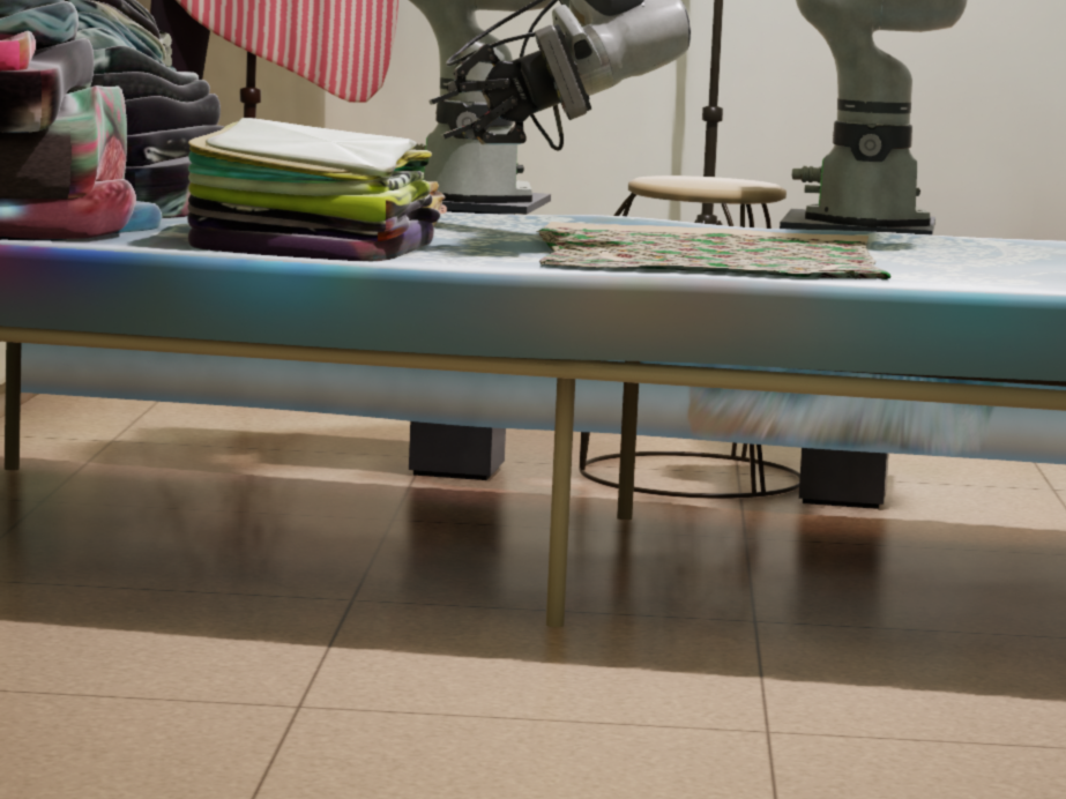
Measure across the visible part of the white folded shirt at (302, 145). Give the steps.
True size ≈ 23.3 cm
Edge pixels: (219, 134), (399, 158)
Size in pixels = √((399 − 219)² + (158 − 134)²) = 182 px
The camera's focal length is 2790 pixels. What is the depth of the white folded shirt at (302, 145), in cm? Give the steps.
Distance from the camera = focal length × true size / size in pixels = 2790 × 23.3 / 182 = 357.2 cm
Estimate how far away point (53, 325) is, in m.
3.41
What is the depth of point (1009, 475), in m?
4.61
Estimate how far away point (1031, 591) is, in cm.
375.8
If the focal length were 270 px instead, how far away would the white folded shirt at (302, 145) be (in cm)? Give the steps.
Distance from the camera = focal length × true size / size in pixels = 270 × 23.3 / 182 = 34.6 cm
